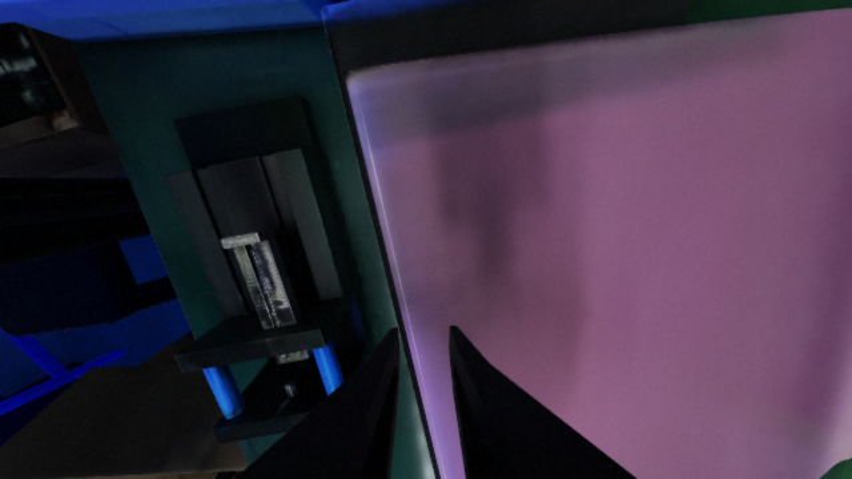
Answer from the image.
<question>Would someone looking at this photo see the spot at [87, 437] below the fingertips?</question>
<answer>Yes.</answer>
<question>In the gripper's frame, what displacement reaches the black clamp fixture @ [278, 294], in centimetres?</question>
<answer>10.0 cm to the left, 2.0 cm down, 6.5 cm forward.</answer>
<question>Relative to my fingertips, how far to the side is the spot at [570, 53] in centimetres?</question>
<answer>6.8 cm to the right.</answer>
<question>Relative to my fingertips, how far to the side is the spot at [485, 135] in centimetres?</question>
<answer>2.9 cm to the right.</answer>
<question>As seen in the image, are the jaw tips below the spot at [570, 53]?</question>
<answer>Yes.</answer>
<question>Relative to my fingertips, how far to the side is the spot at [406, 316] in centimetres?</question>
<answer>0.8 cm to the left.</answer>
